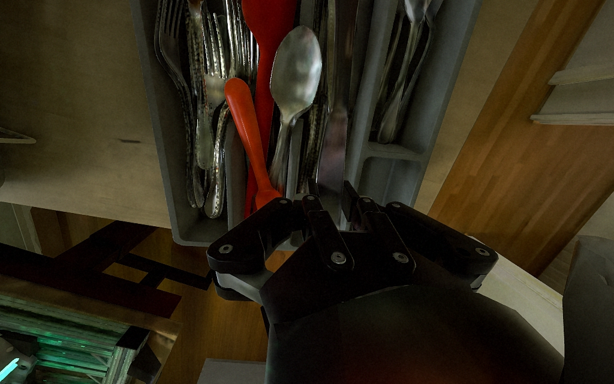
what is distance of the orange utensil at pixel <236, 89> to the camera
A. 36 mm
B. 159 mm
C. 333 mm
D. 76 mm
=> B
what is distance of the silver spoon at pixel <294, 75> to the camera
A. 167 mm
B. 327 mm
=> A
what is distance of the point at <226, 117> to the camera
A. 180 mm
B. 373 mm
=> A
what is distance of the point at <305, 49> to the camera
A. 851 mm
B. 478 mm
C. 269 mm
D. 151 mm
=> D
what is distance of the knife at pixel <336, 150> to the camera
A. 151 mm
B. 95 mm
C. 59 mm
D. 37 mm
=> A
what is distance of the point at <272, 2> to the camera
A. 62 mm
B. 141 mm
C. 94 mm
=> B
